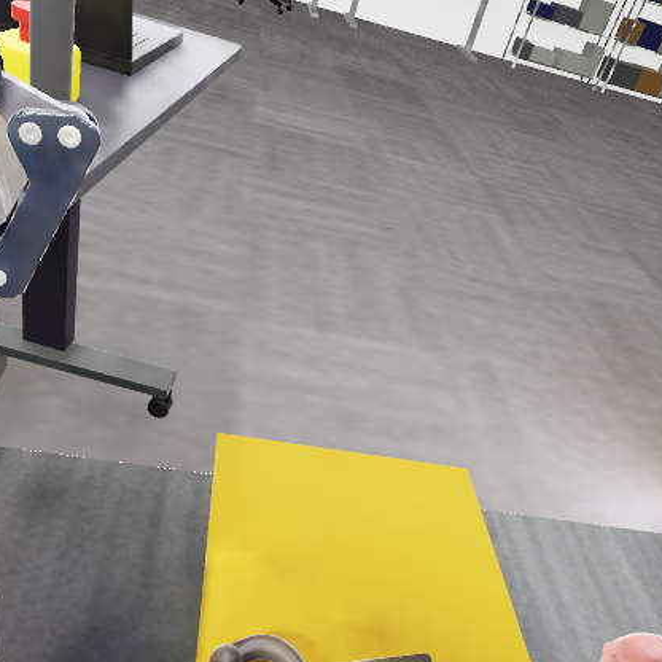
Is the point at column 118, row 45 more remote from the camera than the point at column 3, row 43? Reply YES or NO.
YES
how far is it the point at column 18, row 64 to the point at column 144, row 53
Measure in mm. Just the number.
274
Compute the depth of the point at column 38, row 113 in camera coordinates. Measure in mm. Just the number.
180
Tell me the distance between the camera and the point at column 18, row 64. Measure in mm. Just the number.
661
Report the depth value at the point at column 144, row 53. Measure in mm. Just the number.
905
I want to know how far the point at column 124, row 29 is from the camera. Measure in mm. Just the number.
826
Distance of the point at column 21, row 280 from the lens? Measure in mm. Just the number.
198
